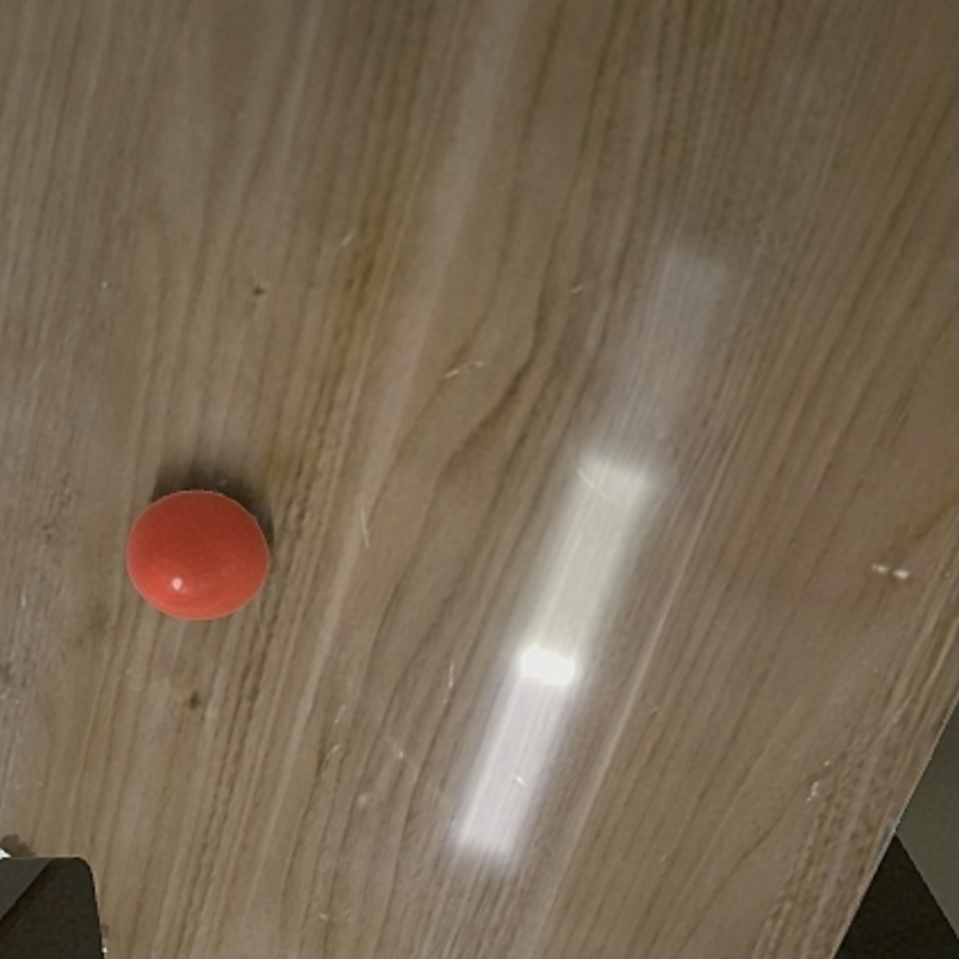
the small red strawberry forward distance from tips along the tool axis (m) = 0.190
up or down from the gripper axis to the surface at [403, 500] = down
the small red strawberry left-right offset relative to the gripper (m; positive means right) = -0.105
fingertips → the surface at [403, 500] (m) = 0.242
